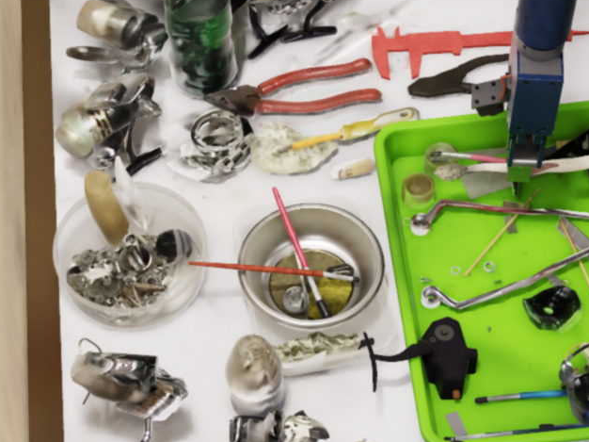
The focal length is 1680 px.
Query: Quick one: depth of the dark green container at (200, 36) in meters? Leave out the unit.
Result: 1.69
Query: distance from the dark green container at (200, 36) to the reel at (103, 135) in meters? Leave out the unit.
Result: 0.14
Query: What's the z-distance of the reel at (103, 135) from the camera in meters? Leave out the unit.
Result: 1.67
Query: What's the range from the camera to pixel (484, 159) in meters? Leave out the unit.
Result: 1.69
